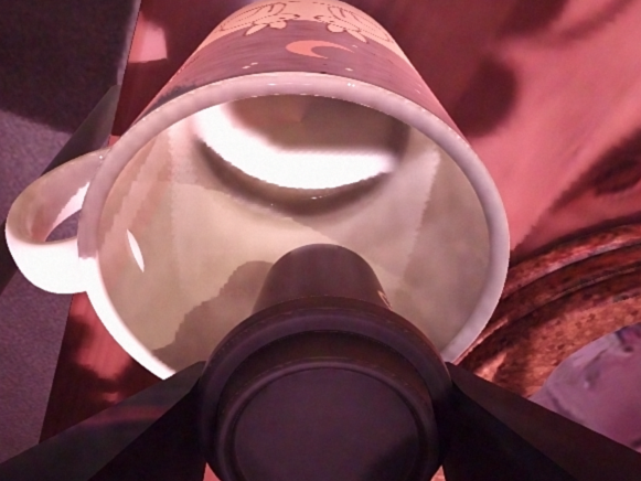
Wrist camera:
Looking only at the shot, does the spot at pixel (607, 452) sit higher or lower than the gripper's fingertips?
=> Lower
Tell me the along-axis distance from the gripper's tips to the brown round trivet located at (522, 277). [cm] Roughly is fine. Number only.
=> 11
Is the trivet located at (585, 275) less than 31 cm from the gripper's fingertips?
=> Yes
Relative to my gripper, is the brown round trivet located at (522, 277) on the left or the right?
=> right
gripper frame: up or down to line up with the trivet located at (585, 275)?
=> down
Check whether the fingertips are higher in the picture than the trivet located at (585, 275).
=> No
